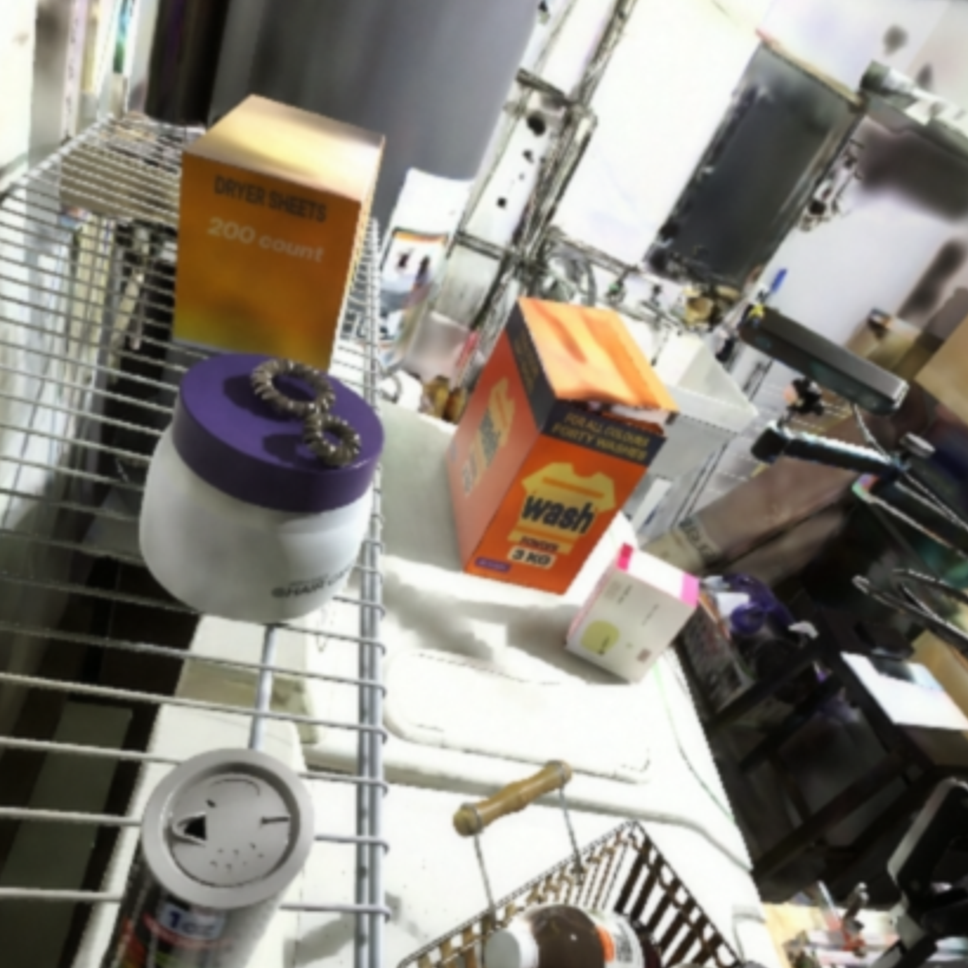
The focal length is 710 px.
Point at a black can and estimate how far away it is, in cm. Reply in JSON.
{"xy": [190, 862], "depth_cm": 16.1}
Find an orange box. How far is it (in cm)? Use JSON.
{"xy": [518, 454], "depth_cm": 84.1}
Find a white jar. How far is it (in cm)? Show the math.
Pixel: (282, 581)
Edges: (142, 505), (351, 566)
Apparent size = sqrt((351 - 142)^2 + (566 - 505)^2) = 218 px
True size ≈ 9.5 cm
Distance from the camera = focal length * true size / apparent size = 710 * 9.5 / 218 = 30.9 cm
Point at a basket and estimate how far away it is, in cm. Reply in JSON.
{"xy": [485, 810], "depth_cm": 50.4}
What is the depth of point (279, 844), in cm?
17.2
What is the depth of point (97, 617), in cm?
145.8
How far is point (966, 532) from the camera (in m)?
0.89
